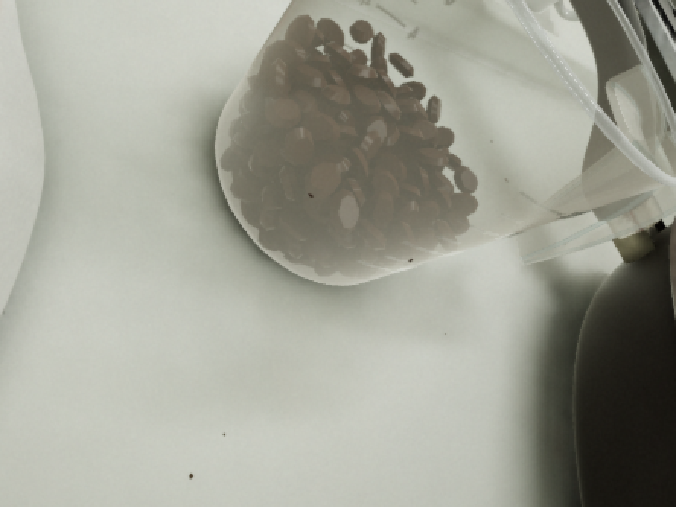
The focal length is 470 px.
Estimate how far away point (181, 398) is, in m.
0.10
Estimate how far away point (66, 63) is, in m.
0.11
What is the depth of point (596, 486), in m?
0.15
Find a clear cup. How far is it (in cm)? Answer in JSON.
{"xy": [433, 37], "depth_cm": 6.6}
